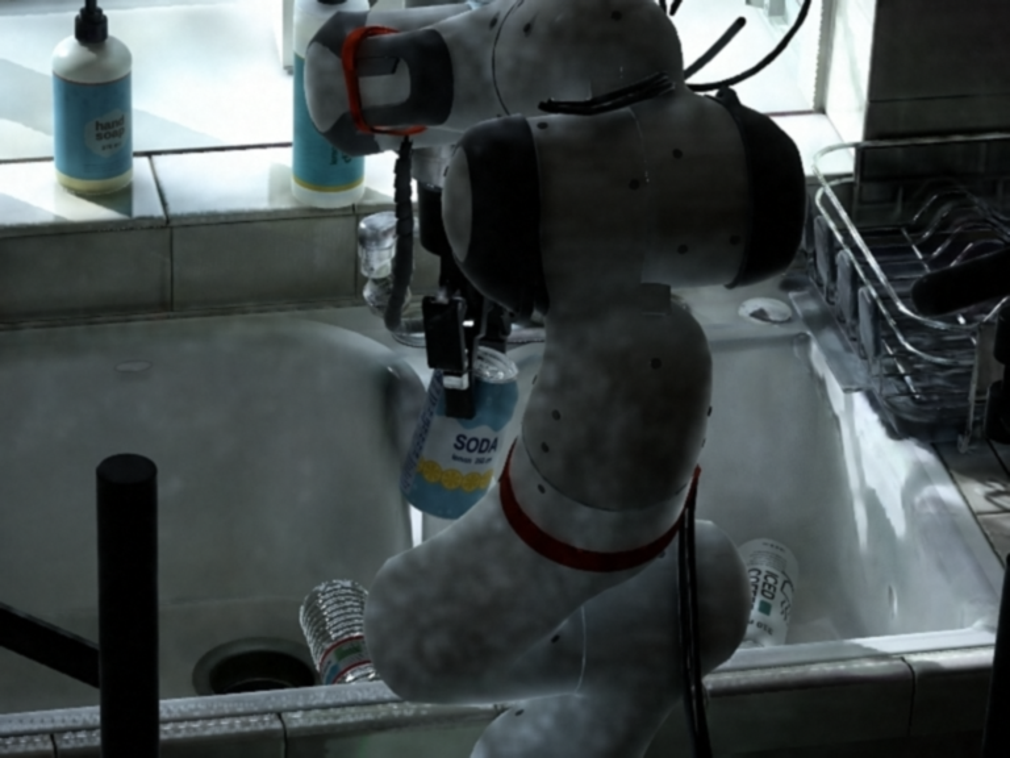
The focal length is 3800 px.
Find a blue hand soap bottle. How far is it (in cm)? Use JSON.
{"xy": [92, 120], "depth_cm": 310.4}
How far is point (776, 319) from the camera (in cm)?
318.4
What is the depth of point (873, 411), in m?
3.073
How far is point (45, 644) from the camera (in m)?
2.239
